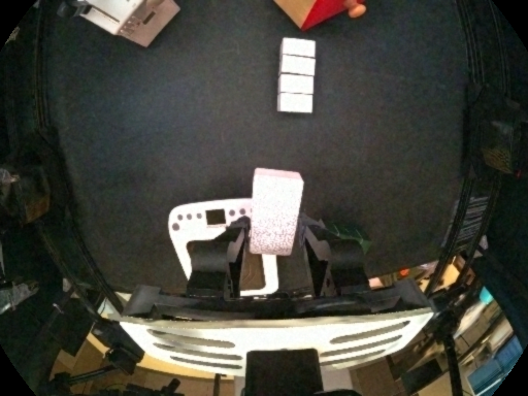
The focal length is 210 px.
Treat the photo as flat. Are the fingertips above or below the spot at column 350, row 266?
above
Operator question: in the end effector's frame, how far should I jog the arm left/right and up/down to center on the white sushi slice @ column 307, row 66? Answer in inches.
1.6 in to the right, 5.7 in up
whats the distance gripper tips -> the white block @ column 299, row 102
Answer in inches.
5.3 in
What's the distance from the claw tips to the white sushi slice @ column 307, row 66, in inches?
6.8 in
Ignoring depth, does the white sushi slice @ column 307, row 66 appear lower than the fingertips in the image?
no
